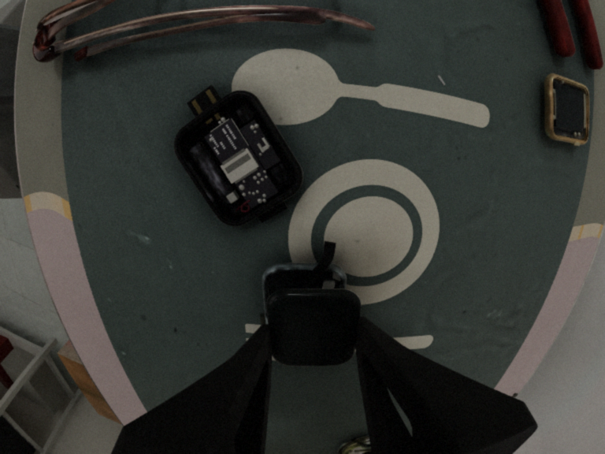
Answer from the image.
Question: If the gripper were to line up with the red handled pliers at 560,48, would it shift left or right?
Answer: Right

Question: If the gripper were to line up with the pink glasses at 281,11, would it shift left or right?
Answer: Left

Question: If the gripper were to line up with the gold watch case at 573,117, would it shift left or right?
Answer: Right

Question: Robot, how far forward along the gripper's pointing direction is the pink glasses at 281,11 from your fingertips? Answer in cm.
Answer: About 1.3 centimeters

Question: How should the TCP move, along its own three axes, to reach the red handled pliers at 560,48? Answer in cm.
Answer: 13.1 centimeters to the right, 13.9 centimeters up and 1.9 centimeters forward

